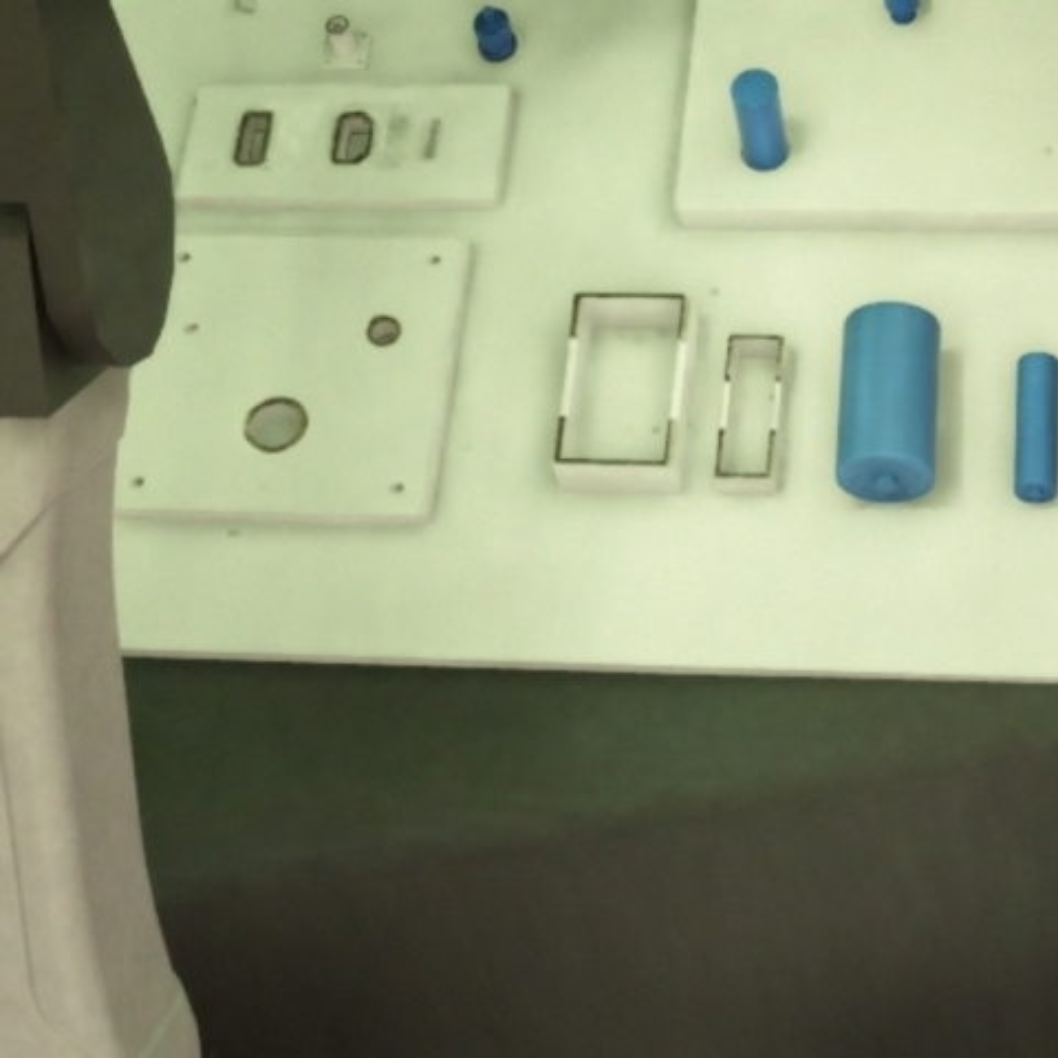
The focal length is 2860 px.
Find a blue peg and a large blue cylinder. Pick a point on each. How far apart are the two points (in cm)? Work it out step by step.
Blue peg: at (752, 100), depth: about 95.5 cm
Large blue cylinder: at (880, 470), depth: about 91.5 cm
Offset across the image: about 13.1 cm
Depth offset = 95.5 - 91.5 = 4.0 cm
Total distance = sqrt(offset across the image^2 + depth offset^2) = sqrt(13.1^2 + 4.0^2) = 13.7 cm
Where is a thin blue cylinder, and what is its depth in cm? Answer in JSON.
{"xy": [1041, 448], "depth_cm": 92.0}
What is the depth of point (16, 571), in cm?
65.0
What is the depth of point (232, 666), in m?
0.943
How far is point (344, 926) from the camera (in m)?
0.931
